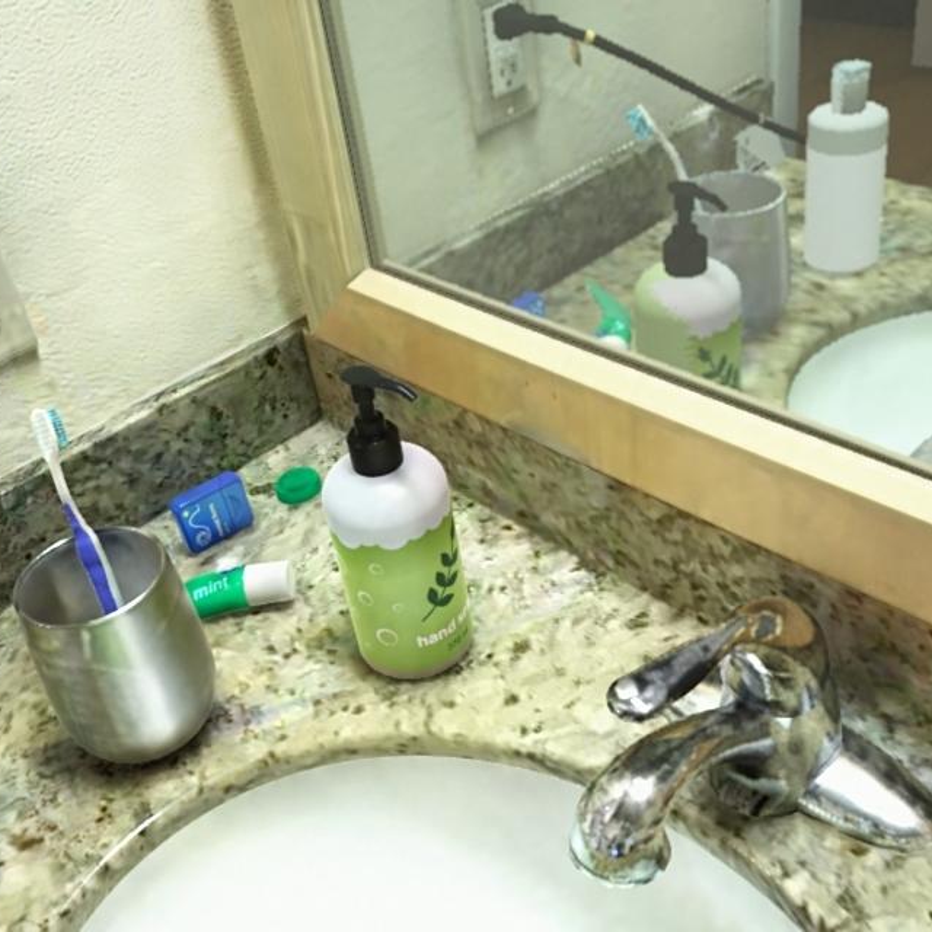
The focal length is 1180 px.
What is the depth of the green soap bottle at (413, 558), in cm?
62.9
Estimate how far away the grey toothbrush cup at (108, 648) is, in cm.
57.6
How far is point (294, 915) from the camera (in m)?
0.661
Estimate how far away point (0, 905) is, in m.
0.573
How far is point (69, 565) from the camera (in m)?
0.631
